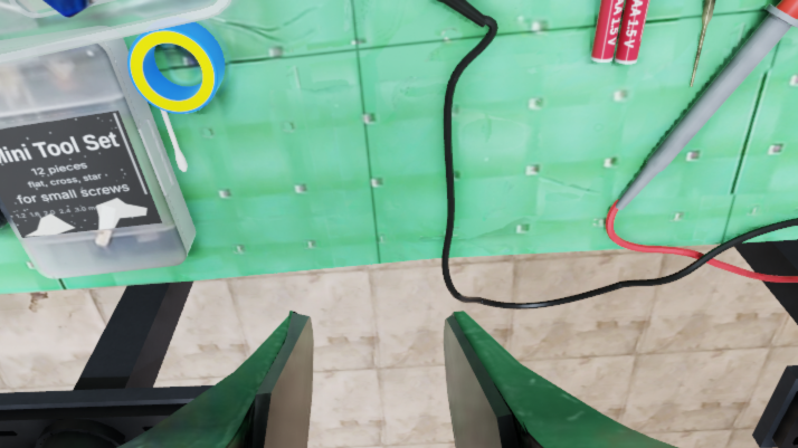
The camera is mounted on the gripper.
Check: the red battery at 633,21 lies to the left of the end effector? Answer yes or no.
No.

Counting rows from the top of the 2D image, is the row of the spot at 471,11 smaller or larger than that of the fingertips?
Smaller.

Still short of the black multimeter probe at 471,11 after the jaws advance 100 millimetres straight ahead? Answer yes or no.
Yes.

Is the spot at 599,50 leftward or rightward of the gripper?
Right.

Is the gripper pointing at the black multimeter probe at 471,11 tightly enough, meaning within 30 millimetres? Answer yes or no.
No.

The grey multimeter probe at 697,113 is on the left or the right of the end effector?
Right.

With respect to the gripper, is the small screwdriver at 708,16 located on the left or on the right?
Right.

